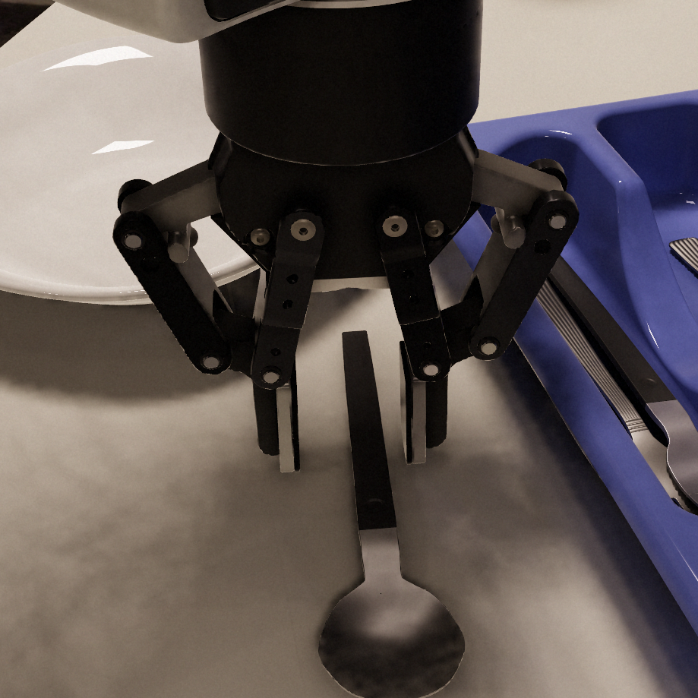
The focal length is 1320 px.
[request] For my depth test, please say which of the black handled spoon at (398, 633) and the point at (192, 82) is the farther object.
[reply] point at (192, 82)
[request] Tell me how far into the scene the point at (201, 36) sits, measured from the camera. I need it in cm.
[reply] 27.4
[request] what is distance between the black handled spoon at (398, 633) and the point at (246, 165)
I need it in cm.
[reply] 14.0
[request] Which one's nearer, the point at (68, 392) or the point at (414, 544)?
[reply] point at (414, 544)
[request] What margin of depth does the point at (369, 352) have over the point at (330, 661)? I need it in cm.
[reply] 12.3
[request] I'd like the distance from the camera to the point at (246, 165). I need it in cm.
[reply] 36.3
